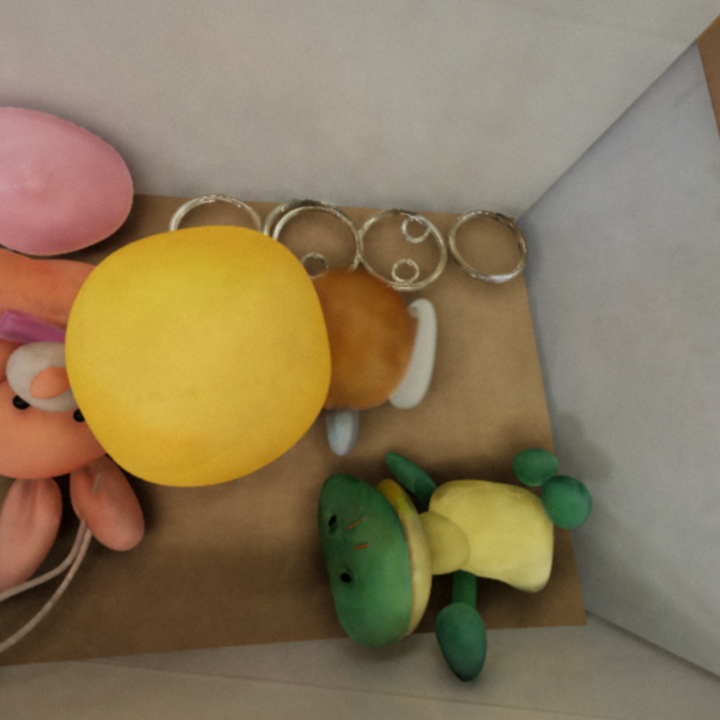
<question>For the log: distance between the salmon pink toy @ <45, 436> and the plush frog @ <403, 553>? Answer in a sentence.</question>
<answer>My estimate is 90 mm.</answer>
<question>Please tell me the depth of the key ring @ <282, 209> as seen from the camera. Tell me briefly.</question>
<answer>About 163 mm from the camera.</answer>
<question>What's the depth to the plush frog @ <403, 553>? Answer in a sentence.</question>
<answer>The camera is 101 mm from the plush frog @ <403, 553>.</answer>
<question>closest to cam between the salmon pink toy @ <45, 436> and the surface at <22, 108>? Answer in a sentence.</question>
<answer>The salmon pink toy @ <45, 436> is nearer.</answer>
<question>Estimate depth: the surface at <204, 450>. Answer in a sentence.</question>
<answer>It's about 80 mm away.</answer>
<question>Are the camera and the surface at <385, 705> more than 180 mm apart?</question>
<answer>no</answer>
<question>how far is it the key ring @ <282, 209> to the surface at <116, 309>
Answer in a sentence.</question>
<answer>It comes to 105 mm.</answer>
